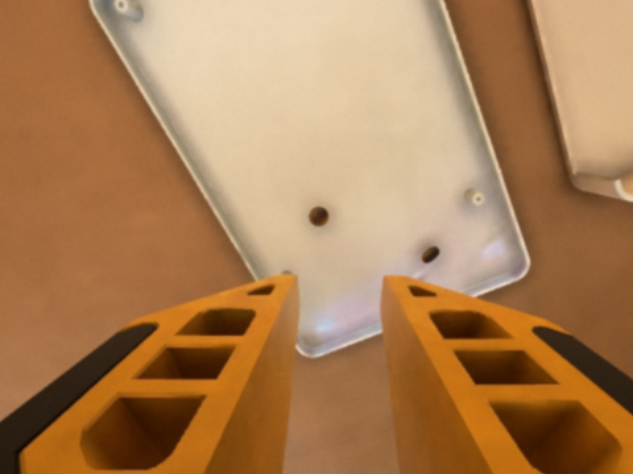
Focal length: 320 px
How much more distant from the viewpoint is the point at x=397, y=83 than the point at x=235, y=307, in millimeters?
=> Roughly 57 mm farther from the camera.
How far do you reckon the point at x=397, y=83 is from the point at x=456, y=166, in millimeters?
=> approx 40 mm
How far does the camera sit from the point at x=350, y=192, in millimeters?
=> Around 135 mm.
Between the point at x=455, y=165 and the point at x=251, y=221, how far is it, in millimeters?
=> Best guess: 88 mm.
What is the distance between the camera and the point at x=251, y=221, in millimeters?
=> I'd say 143 mm.
